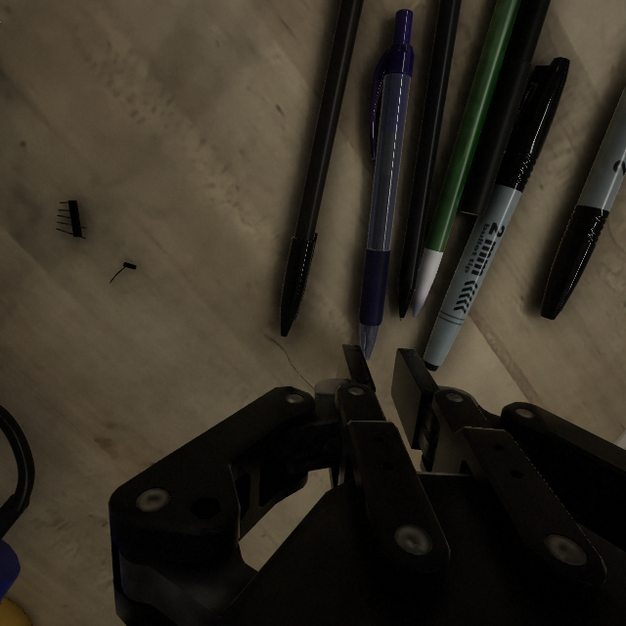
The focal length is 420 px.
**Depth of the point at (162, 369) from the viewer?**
0.201 m

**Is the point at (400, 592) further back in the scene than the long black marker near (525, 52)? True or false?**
false

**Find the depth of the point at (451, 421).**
0.111 m

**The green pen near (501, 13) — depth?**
0.157 m

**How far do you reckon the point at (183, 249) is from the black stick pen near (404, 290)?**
0.100 m

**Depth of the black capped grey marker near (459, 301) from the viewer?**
0.184 m

